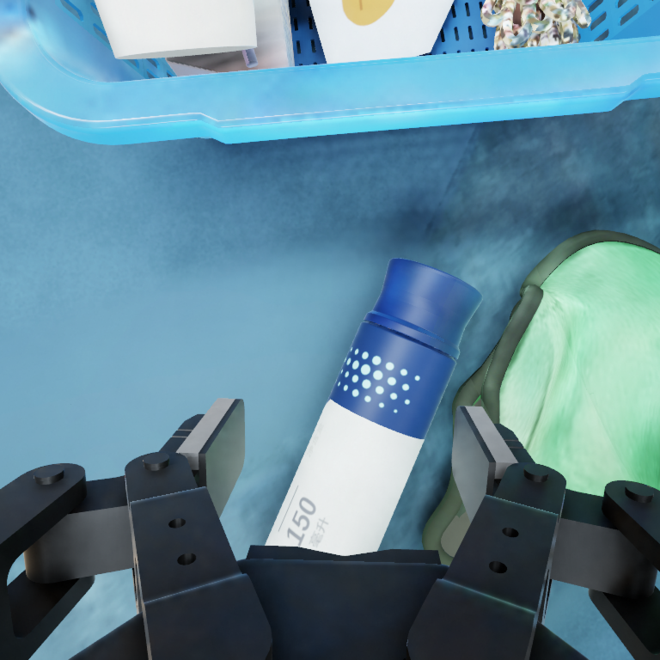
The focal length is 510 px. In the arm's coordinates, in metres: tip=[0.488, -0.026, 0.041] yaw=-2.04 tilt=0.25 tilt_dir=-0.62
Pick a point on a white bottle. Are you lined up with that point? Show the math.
White bottle: pixel (357, 507)
Spot straight below the gripper: (344, 403)
Gap right in the picture ≈ 0.007 m
Gap up in the picture ≈ -0.042 m
Picture right, in the arm's axes = (cos(yaw), sin(yaw)) = (cos(-2.04), sin(-2.04)) = (-0.452, -0.892)
Picture up, in the arm's axes = (-sin(yaw), cos(yaw)) = (0.892, -0.452)
Move = gap right × picture right + gap up × picture up = 0.007 × (-0.452, -0.892) + (-0.042) × (0.892, -0.452) = (-0.041, 0.013) m
Target = tip + move = (0.488, -0.026) + (-0.041, 0.013) = (0.447, -0.013) m
Distance to move = √((-0.041)² + 0.013²) = 0.043 m
Lined up (within 0.02 m)? 0.043 ≥ 0.02, so no
